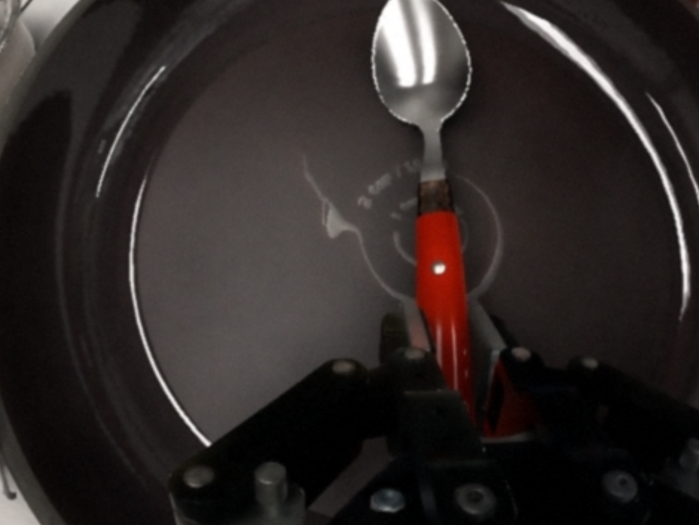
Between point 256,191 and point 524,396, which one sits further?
point 256,191

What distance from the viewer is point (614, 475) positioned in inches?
2.70

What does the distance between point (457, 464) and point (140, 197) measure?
0.534 ft

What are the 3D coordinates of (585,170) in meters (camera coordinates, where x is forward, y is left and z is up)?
(0.196, -0.103, 0.039)

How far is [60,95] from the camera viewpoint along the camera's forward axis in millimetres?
157

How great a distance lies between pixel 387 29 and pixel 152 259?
0.455 feet

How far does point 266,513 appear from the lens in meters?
0.080

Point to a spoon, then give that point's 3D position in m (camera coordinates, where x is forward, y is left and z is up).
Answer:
(412, 33), at (0.198, -0.028, 0.099)

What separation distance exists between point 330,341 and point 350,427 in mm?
58

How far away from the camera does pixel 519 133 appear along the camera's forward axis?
0.199 m

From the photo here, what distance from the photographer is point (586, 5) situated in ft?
0.653

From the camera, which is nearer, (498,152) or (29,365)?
(29,365)

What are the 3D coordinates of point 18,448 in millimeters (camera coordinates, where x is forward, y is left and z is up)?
(109, 91, -53)

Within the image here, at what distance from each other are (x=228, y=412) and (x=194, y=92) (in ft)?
0.443

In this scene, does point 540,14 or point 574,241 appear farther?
point 540,14

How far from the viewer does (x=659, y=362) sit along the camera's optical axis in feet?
0.568

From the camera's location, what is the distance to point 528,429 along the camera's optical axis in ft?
0.325

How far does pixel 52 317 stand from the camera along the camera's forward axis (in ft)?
0.491
